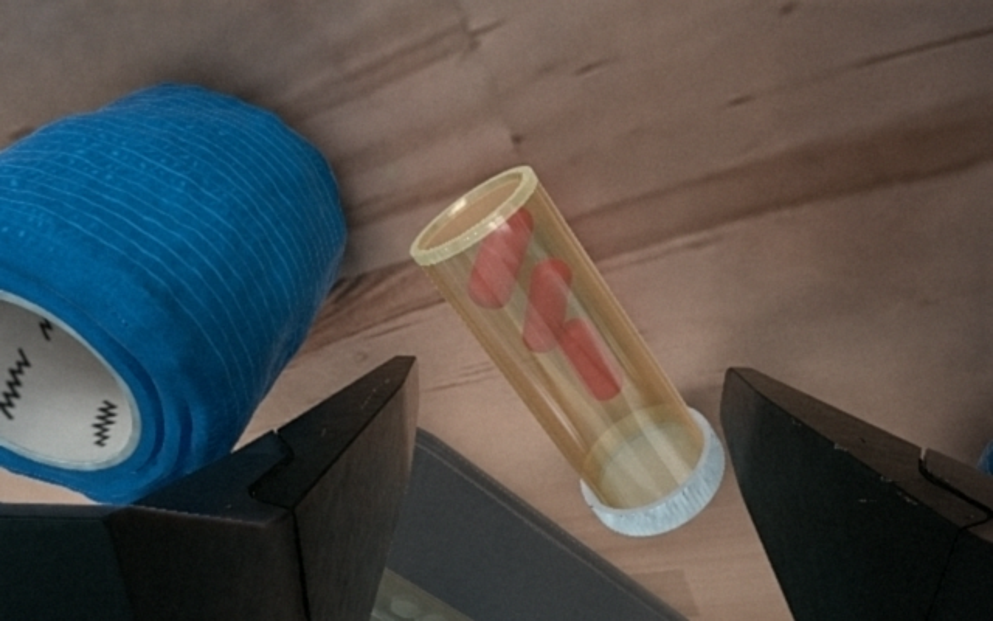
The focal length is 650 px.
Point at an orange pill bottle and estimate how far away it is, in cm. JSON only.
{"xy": [602, 426], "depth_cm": 10.2}
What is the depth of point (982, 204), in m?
0.098
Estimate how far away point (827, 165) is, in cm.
9.8
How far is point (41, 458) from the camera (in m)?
0.086
